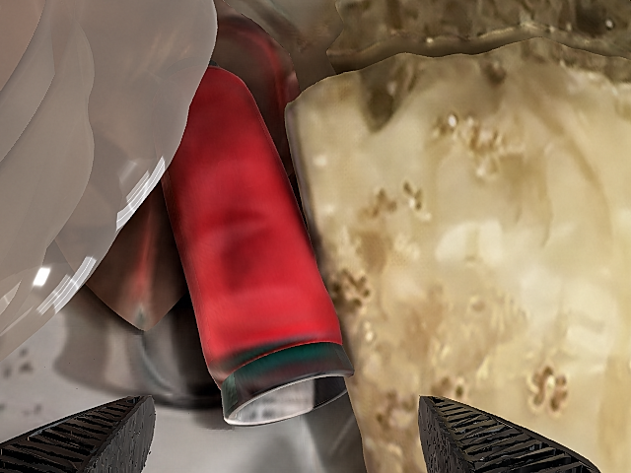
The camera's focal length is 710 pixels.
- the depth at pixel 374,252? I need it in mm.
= 235
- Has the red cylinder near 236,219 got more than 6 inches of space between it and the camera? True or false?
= true
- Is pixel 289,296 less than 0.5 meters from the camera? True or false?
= true
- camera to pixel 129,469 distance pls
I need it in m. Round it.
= 0.16
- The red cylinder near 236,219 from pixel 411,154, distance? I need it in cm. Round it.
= 7
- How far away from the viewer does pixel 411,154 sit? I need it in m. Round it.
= 0.25
